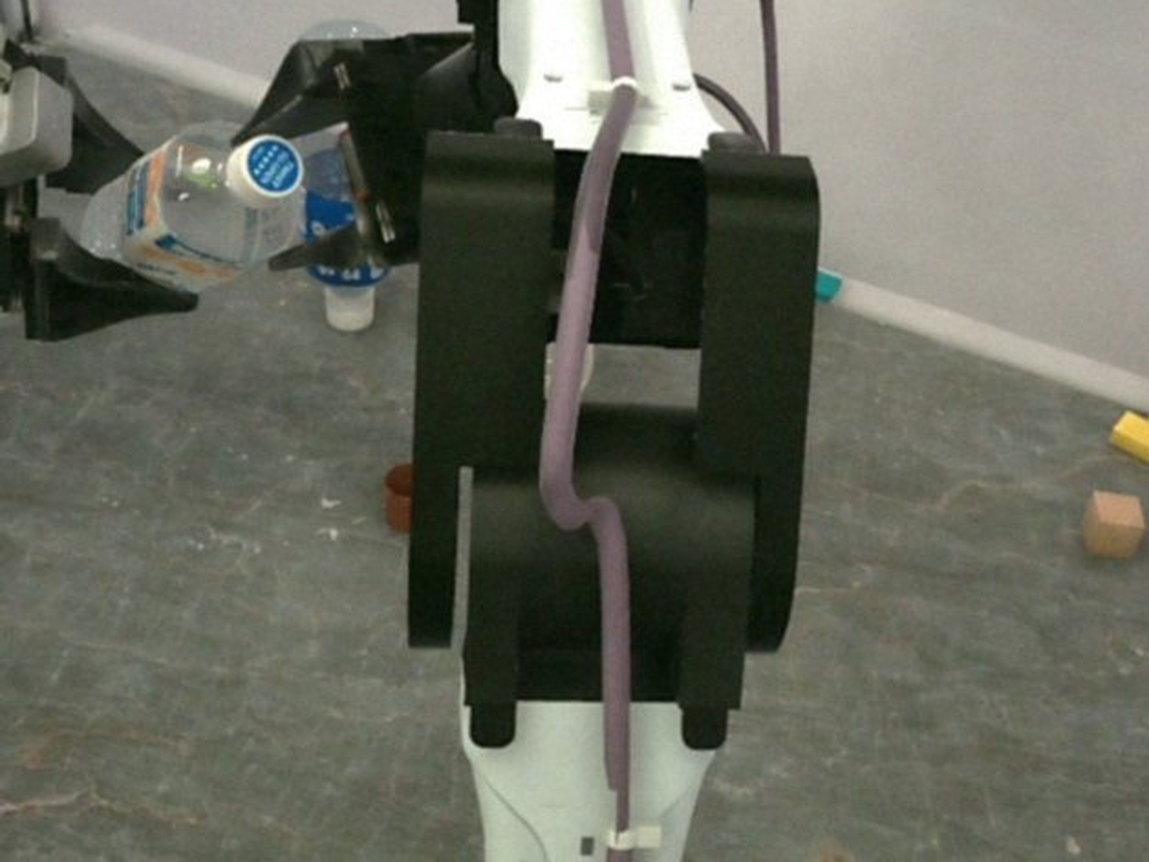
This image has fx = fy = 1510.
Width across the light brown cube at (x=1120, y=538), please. It's about 1.5 in across.
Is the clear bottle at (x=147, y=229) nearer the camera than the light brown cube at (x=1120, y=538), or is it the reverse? The nearer one is the clear bottle.
